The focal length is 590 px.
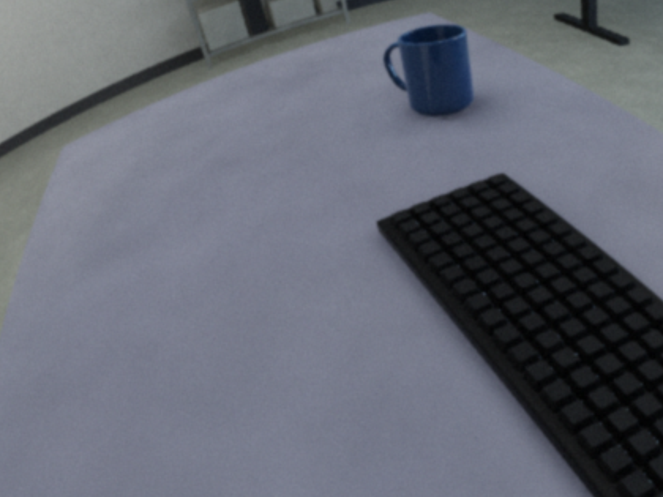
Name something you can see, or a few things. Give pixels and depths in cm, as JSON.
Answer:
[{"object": "desk mug", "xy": [438, 49], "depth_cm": 64.3}]

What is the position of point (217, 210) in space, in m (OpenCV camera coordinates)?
(-0.126, -0.044, 0.648)

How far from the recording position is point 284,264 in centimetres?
52.7

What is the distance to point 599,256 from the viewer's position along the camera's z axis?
40.0 cm

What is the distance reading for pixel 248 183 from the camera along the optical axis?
2.224 feet

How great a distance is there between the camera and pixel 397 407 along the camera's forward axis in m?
0.364

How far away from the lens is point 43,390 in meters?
0.493

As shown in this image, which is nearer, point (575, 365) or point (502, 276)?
point (575, 365)

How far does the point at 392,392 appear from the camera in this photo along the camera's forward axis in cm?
37.5

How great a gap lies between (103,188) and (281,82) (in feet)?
1.071

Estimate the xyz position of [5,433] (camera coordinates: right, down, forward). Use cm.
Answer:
(-30.1, 14.3, 46.4)

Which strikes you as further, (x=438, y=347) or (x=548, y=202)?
(x=548, y=202)

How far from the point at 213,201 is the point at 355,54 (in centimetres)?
45.0

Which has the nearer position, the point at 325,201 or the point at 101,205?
the point at 325,201

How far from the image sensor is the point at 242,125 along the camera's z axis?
0.840 metres

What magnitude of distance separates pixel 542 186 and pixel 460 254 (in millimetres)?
143

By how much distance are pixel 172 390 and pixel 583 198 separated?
382mm

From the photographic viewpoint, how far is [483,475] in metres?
0.306
